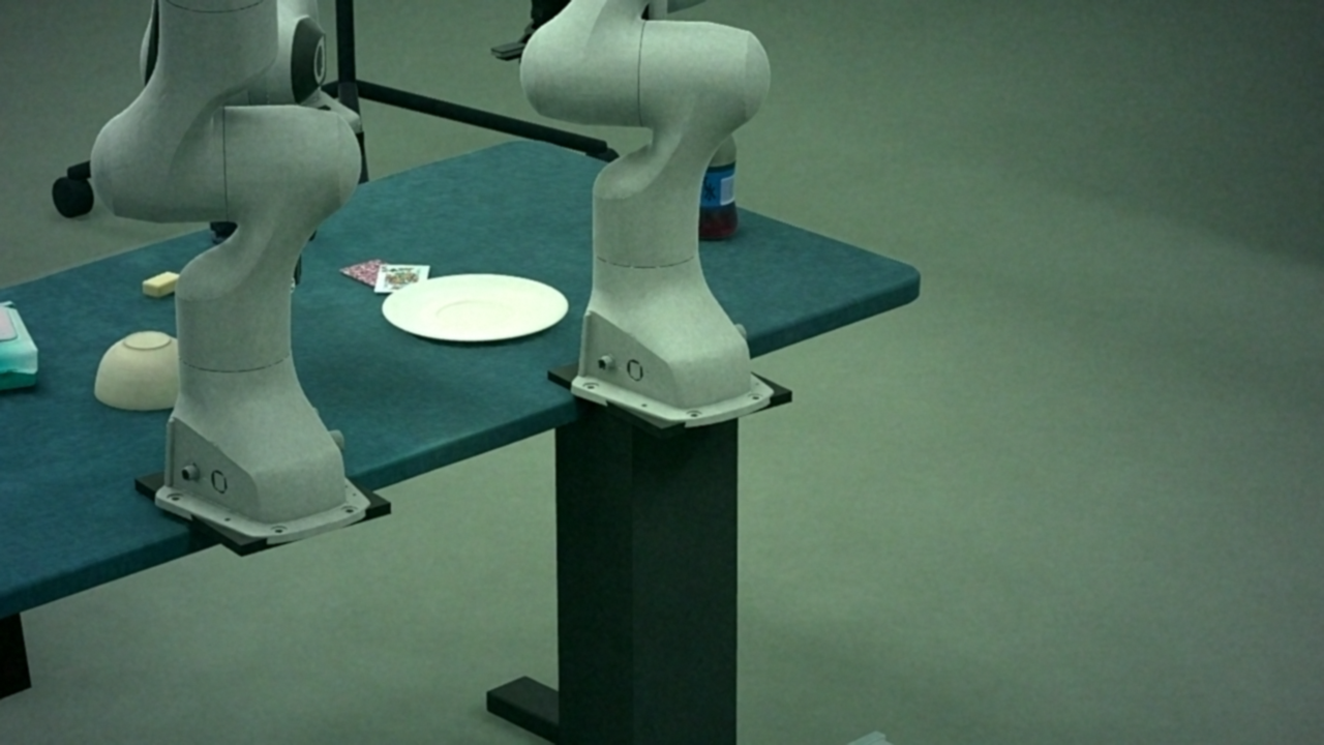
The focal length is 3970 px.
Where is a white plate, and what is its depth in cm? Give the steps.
Position in the image: (454, 303)
Edges: (382, 307), (567, 307)
Size in pixels = 567 - 382 = 185 px
Actual size: about 20.4 cm
Depth = focal length * actual size / size in pixels = 3970 * 20.4 / 185 = 437.8 cm
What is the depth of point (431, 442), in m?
4.053
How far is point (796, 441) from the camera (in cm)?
592.5
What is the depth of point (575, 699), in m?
4.343
